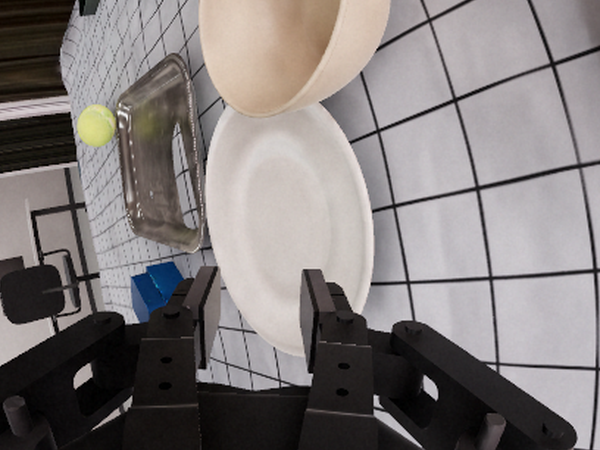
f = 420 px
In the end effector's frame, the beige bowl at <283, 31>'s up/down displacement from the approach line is 114mm up.
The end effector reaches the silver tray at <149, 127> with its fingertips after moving 138mm to the left, 51mm up and 350mm forward.
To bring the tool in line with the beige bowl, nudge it right.
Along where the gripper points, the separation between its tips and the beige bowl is 112mm.
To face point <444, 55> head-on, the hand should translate 79mm to the right and 95mm up.
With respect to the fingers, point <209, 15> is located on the left.
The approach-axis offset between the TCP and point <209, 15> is 105mm.
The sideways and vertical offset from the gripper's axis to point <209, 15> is 31mm to the left and 123mm up.
